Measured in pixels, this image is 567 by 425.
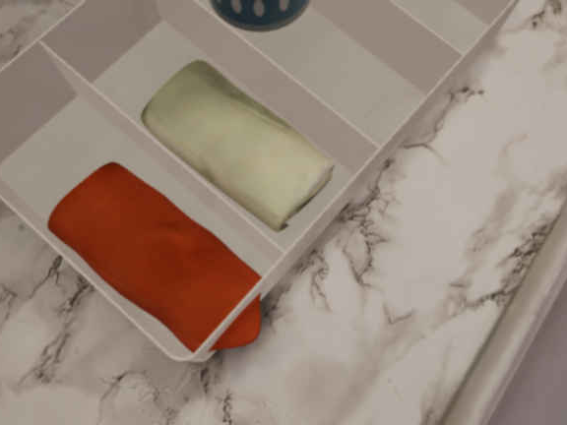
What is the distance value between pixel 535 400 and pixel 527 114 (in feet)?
0.583

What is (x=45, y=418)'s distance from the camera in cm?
29.6

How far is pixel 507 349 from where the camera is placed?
1.005 feet

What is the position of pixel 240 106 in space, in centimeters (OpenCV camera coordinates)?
(-2.3, -5.8, 31.0)

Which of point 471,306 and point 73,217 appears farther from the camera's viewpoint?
point 471,306

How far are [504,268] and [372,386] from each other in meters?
0.103

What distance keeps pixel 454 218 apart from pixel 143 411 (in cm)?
20.4

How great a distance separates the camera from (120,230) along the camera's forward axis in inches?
11.17

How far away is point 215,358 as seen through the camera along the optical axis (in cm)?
30.5

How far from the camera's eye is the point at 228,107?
30.8 centimetres

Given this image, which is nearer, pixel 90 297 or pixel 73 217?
pixel 73 217

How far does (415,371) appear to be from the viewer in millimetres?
303

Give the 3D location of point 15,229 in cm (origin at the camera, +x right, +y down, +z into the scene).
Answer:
(-15.2, 1.0, 32.5)

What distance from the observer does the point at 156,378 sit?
0.302 m

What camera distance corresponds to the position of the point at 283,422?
0.296 m

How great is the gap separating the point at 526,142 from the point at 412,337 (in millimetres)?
142

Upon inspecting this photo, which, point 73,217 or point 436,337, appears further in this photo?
point 436,337

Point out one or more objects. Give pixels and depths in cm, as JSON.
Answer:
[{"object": "pale green rolled cloth", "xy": [275, 186], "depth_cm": 29.5}, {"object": "rust red rolled cloth", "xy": [106, 203], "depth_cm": 28.7}]
